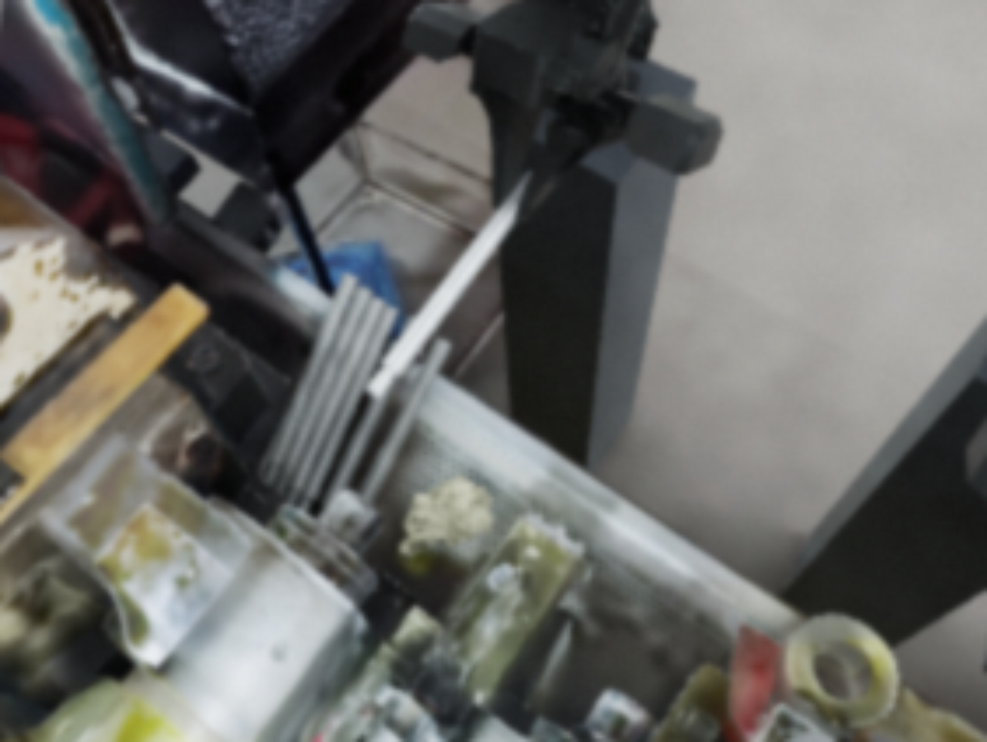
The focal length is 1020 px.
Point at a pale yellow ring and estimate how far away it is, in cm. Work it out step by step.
Location: (852, 652)
Endpoints: (800, 713), (878, 635)
Size in pixels = sqrt((878 - 800)**2 + (713 - 635)**2) = 110 px
Actual size ~ 6.6 cm
Depth = focal length * actual size / size in pixels = 1020 * 6.6 / 110 = 61.2 cm
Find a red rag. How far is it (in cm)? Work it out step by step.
Location: (747, 677)
Endpoints: (740, 734), (759, 630)
Size in pixels = sqrt((759 - 740)**2 + (734 - 630)**2) = 106 px
Actual size ~ 6.2 cm
Depth = focal length * actual size / size in pixels = 1020 * 6.2 / 106 = 59.7 cm
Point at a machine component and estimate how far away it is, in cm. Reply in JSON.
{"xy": [19, 614], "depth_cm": 53.1}
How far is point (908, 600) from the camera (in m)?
1.170
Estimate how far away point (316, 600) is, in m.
0.482
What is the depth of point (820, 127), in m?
1.955
